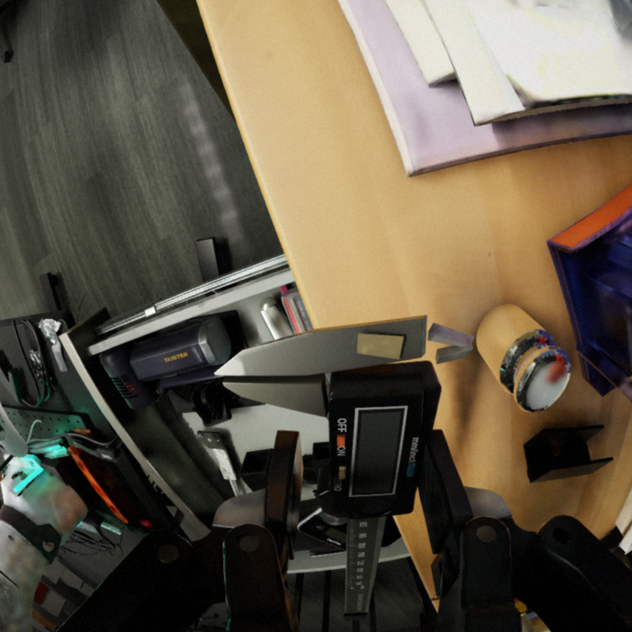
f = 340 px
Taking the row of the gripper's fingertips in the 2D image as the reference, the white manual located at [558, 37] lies above it.
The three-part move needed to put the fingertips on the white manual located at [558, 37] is 7.2 centimeters right, 14.7 centimeters up and 2.0 centimeters forward.
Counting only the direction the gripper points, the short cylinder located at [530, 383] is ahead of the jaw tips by 3.5 centimeters.
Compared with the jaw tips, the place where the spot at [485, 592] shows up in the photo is lower.
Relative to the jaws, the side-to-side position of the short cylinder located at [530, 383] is 8.4 centimeters right.
